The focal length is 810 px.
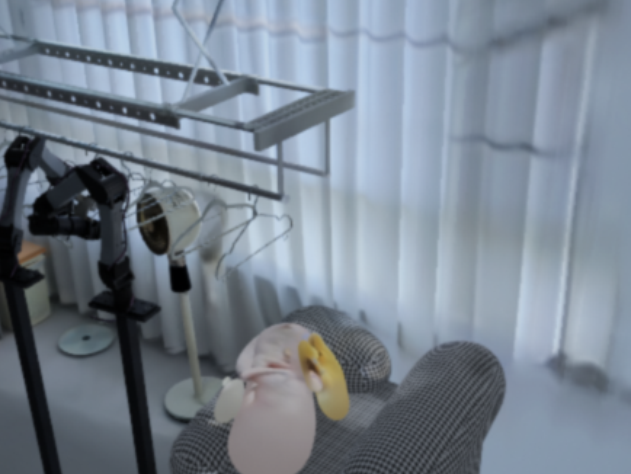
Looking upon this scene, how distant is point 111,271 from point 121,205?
0.655 ft

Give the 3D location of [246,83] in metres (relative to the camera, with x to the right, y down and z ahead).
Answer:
(-0.228, -0.506, 2.690)

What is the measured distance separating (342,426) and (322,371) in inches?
8.06

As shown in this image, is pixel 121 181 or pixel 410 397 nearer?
pixel 121 181

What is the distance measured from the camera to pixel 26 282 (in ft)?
8.339

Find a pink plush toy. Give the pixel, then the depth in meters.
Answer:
(284, 410), 2.645 meters

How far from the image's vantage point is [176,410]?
3.633 meters

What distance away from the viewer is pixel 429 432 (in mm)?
2385

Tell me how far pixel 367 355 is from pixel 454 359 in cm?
44.3

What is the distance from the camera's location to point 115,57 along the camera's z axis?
9.856 ft

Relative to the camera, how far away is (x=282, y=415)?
8.621ft

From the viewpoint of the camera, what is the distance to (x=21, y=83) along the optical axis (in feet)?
9.111

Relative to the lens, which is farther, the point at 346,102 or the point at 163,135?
the point at 163,135

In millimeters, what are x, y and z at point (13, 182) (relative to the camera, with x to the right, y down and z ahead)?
(-954, -172, 2569)

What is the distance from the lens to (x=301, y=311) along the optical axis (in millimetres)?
3147

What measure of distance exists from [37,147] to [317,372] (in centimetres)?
119.4

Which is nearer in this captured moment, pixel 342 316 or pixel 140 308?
pixel 140 308

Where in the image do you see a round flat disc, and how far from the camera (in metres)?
[77,343], 4.149 metres

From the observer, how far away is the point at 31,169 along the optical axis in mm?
2615
